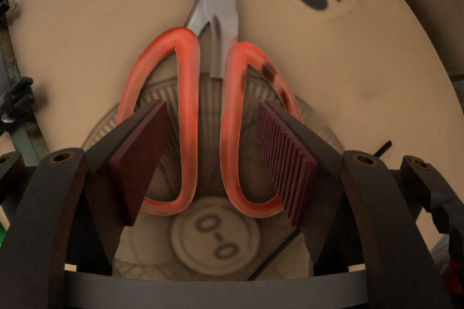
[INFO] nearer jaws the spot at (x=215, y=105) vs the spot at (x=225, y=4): the spot at (x=215, y=105)
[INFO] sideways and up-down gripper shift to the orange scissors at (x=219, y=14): right by 0.4 cm, up by 5.7 cm
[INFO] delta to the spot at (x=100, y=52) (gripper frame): left by 6.9 cm, up by 4.0 cm, forward by 2.9 cm
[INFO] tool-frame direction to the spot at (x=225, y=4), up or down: up
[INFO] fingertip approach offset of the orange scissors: 2.7 cm
